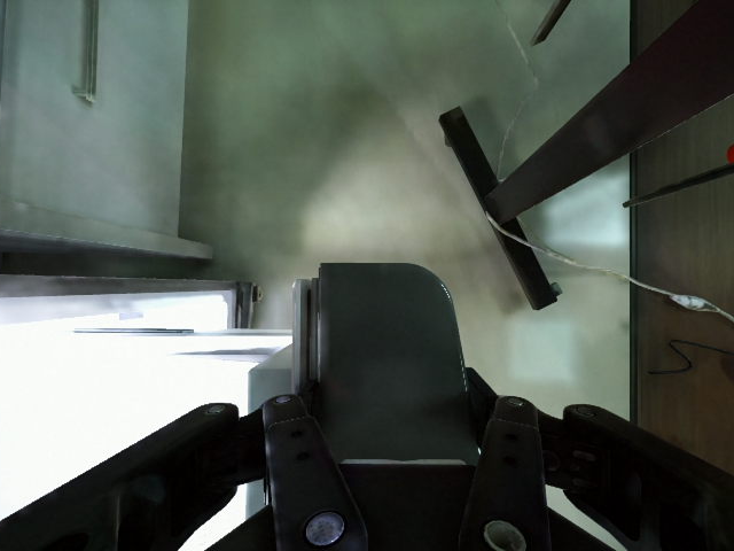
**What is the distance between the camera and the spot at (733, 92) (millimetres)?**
220 millimetres

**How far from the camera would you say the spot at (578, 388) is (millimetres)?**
782 millimetres

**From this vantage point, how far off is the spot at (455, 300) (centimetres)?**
81.8 centimetres

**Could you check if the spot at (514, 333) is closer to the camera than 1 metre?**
yep

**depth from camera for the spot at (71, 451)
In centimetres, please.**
45.8 centimetres

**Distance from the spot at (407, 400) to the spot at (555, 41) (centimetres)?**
119.6 centimetres

